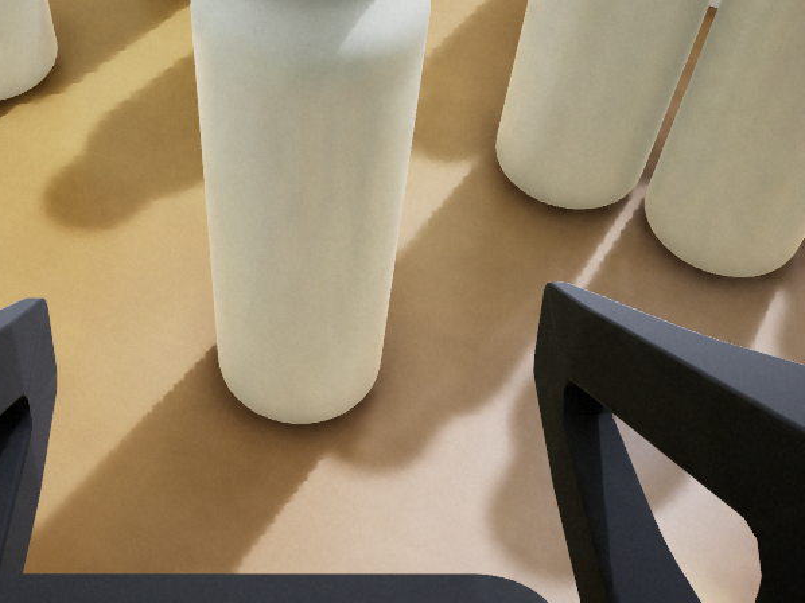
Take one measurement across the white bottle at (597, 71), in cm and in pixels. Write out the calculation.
Physical span ≈ 3.7 cm
Opposite edges: (515, 52), (675, 89)
Span in the image = √((675 − 515)² + (89 − 52)²) = 164 px
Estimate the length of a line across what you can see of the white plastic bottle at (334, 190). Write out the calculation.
Physical span ≈ 3.5 cm
Opposite edges: (204, 190), (405, 190)
Span in the image = 405 − 204 = 201 px
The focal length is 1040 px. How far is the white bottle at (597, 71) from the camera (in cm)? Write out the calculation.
Depth = focal length × physical span / span in the image = 1040 × 3.7 / 164 = 23.5 cm
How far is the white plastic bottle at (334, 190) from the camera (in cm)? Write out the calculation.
Depth = focal length × physical span / span in the image = 1040 × 3.5 / 201 = 18.1 cm
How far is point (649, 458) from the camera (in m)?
0.220
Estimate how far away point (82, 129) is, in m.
0.280
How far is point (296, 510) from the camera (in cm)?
21.2
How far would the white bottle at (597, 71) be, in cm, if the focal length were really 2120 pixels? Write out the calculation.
Depth = focal length × physical span / span in the image = 2120 × 3.7 / 164 = 47.8 cm
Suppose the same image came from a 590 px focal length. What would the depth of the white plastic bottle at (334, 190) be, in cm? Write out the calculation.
Depth = focal length × physical span / span in the image = 590 × 3.5 / 201 = 10.3 cm
